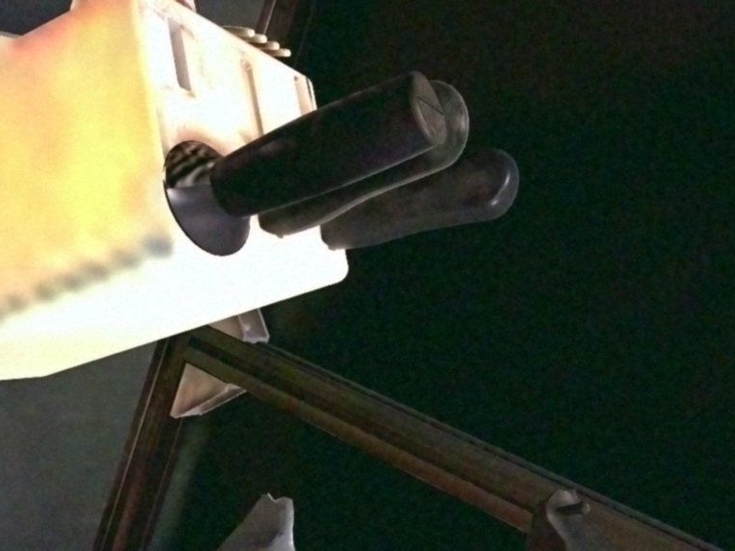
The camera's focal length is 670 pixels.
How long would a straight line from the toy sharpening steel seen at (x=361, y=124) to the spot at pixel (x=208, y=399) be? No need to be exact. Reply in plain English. roughly 23 cm
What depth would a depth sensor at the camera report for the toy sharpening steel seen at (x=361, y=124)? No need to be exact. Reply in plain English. Its depth is about 12 cm.
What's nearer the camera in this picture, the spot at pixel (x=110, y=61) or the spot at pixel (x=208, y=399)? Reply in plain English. Should be the spot at pixel (x=110, y=61).
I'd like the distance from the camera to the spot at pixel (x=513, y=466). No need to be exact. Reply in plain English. I'd estimate 25 cm.
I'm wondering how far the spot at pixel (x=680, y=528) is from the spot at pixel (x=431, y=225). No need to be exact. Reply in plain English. roughly 16 cm
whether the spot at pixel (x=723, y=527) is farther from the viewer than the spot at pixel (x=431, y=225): yes
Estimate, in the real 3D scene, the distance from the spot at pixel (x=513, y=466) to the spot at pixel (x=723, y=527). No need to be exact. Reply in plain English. 8 cm
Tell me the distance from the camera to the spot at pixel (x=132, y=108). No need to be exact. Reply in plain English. 15 cm or so.
